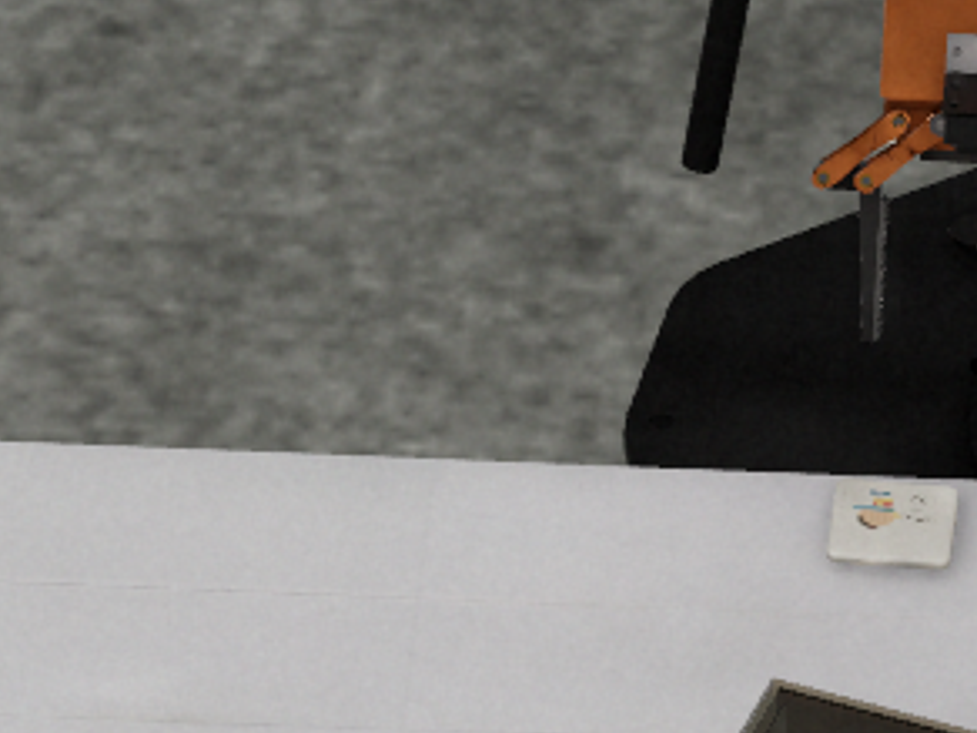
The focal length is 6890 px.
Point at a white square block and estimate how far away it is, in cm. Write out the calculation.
Position in the image: (881, 527)
Endpoints: (829, 519), (953, 529)
Size in the image = √((953 - 829)² + (529 - 519)²) = 124 px
Actual size ≈ 5.7 cm
Depth = focal length · actual size / size in the image = 6890 · 5.7 / 124 = 316.7 cm
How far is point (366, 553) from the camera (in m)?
3.163
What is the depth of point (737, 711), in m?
3.098
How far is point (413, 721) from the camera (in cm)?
308.1
